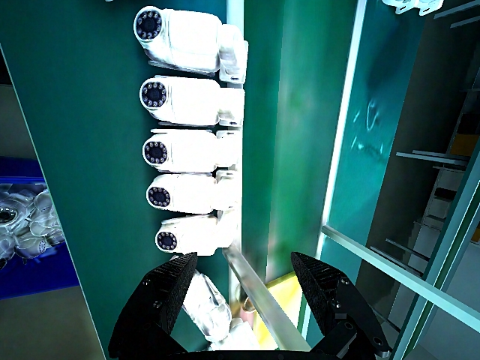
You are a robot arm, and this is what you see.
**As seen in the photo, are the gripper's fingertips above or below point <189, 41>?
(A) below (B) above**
A

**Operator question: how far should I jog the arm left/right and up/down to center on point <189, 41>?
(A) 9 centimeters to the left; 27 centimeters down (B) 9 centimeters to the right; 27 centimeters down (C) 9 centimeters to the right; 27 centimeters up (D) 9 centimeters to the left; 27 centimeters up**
D

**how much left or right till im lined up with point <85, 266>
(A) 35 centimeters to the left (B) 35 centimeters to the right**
A

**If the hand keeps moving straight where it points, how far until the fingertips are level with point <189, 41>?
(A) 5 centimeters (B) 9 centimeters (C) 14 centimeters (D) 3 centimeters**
C

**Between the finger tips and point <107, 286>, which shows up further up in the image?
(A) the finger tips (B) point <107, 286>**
A

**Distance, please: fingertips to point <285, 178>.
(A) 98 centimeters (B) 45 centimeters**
B

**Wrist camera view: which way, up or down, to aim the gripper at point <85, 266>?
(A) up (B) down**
B

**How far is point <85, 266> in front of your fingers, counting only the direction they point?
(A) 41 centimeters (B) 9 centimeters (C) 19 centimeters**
C

